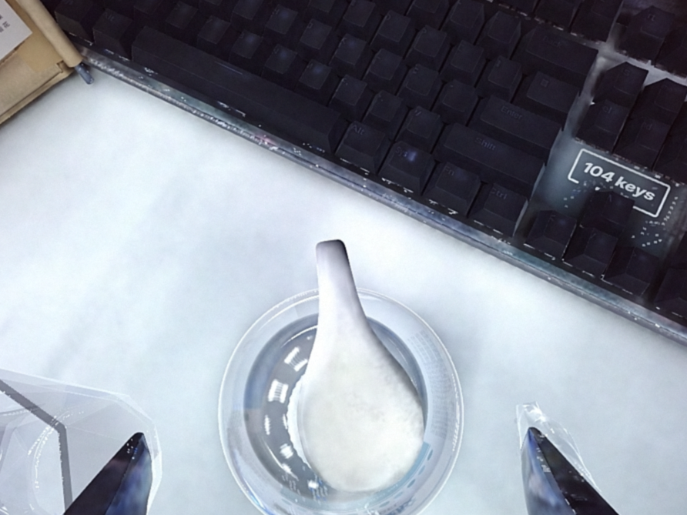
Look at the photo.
Question: Could you estimate how far the spot at (681, 473) is from the camera? Tell me briefly.
Answer: It's roughly 9.5 inches from the lens.

Question: Could you estimate how far the spot at (425, 279) is from the camera? Tell me briefly.
Answer: It's roughly 10.3 inches from the lens.

Question: Could you estimate how far the spot at (502, 309) is from the camera? Tell me briefly.
Answer: It's roughly 10.2 inches from the lens.

